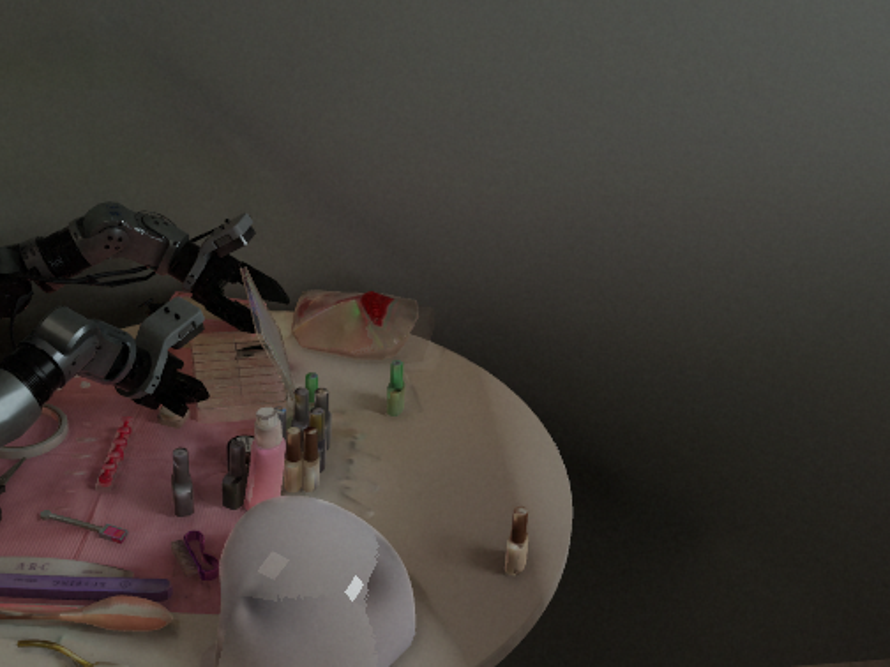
Question: width check, the clear plastic bag vs 40mm: is it wider
(yes/no)
Answer: Yes.

Question: Not the pixel distance, the real one: how far is the peach brush @ (129,609) from the purple nail brush @ (184,560)?
Answer: Approx. 89mm.

Question: Q: distance between the clear plastic bag @ (382,322) and the purple nail buffer @ (55,586)?
Answer: Approx. 534mm.

Question: Is the clear plastic bag nearer the camera than the purple nail buffer, or is it the reverse?
Answer: The purple nail buffer.

